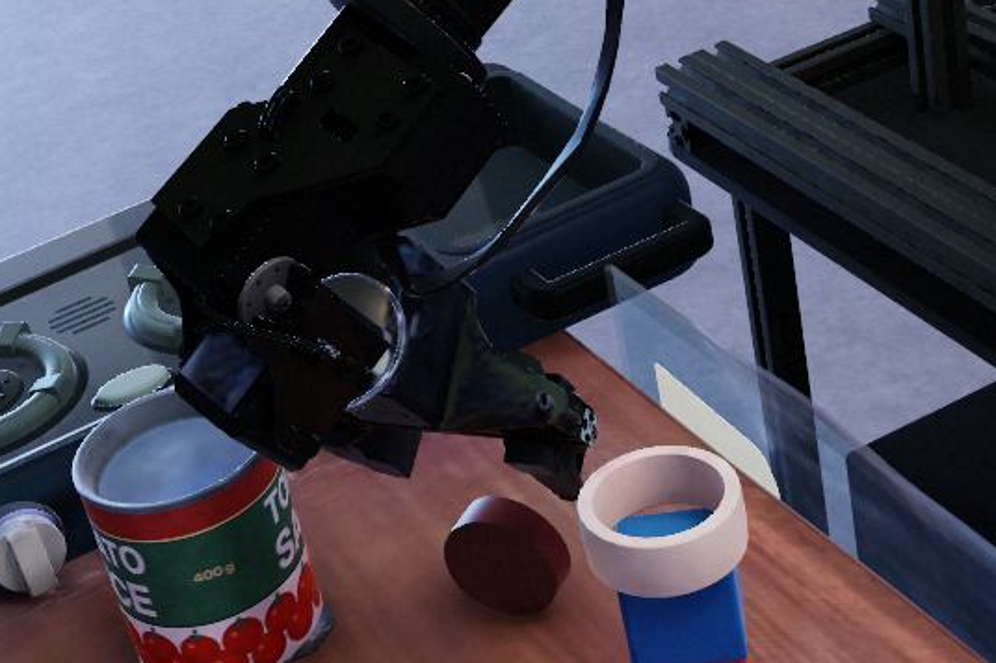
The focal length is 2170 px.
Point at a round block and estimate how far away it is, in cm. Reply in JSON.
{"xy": [510, 569], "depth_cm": 71.7}
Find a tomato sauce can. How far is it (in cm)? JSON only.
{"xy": [162, 539], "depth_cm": 69.7}
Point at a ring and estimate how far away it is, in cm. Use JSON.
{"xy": [712, 485], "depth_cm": 55.4}
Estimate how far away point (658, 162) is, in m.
0.89
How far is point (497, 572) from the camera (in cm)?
72.1
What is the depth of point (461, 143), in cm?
53.8
